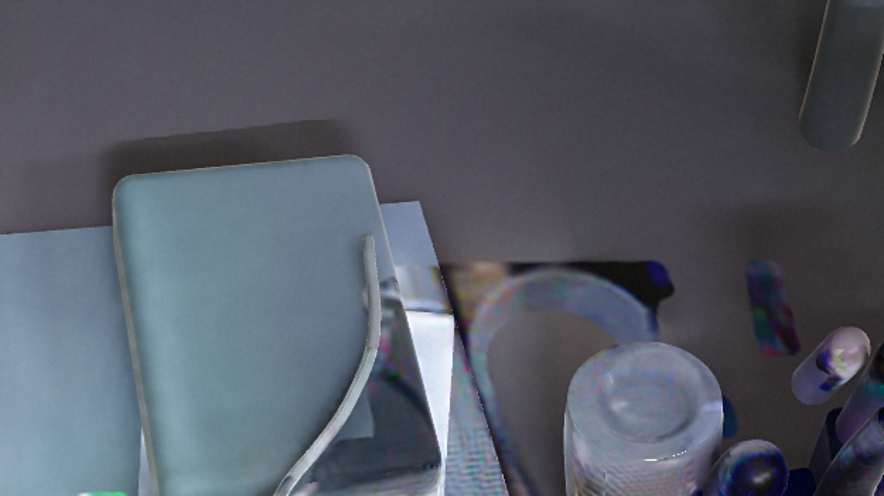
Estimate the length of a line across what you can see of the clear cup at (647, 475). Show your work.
True size ≈ 4.5 cm
Opposite edges: (566, 475), (707, 475)
Size in the image = 707 - 566 = 141 px
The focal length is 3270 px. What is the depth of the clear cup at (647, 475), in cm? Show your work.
Depth = focal length × true size / size in the image = 3270 × 4.5 / 141 = 104.4 cm
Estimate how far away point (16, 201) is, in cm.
115.6
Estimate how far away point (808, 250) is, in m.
1.18
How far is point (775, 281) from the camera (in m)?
1.17
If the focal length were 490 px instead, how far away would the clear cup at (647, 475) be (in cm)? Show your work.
Depth = focal length × true size / size in the image = 490 × 4.5 / 141 = 15.6 cm
